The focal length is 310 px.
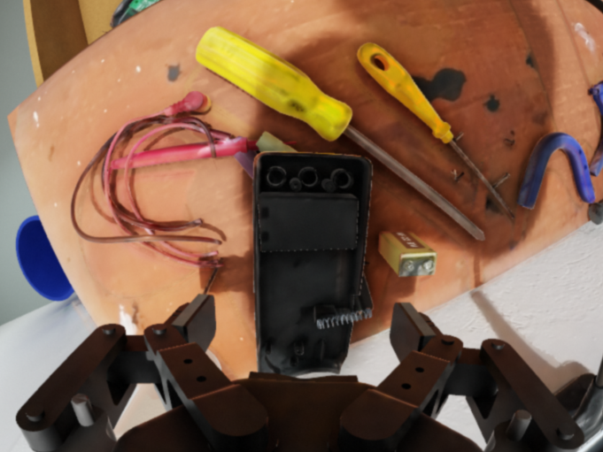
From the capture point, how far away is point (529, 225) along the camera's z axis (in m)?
0.227

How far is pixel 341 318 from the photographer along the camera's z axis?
0.200 meters

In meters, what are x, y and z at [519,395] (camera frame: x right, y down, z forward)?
(0.059, 0.046, 0.062)

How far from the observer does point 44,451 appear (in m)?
0.041

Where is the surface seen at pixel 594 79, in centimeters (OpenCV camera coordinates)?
(29.4, -14.8, 19.1)

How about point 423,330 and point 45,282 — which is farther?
point 45,282

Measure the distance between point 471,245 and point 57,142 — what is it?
34.3cm

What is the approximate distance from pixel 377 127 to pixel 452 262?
12.2 centimetres

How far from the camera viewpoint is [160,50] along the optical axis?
17.9 centimetres

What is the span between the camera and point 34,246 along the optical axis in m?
0.784

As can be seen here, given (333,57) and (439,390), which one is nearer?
(439,390)

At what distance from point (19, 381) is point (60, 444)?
64.7 cm

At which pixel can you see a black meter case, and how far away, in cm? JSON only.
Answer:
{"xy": [294, 274], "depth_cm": 21.0}

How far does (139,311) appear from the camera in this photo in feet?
0.754

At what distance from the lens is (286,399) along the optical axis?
71 mm

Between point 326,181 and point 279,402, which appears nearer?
point 279,402

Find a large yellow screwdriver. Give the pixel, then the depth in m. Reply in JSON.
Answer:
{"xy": [275, 92], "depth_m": 0.167}

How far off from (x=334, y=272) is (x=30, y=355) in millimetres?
772

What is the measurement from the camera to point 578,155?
0.642 feet
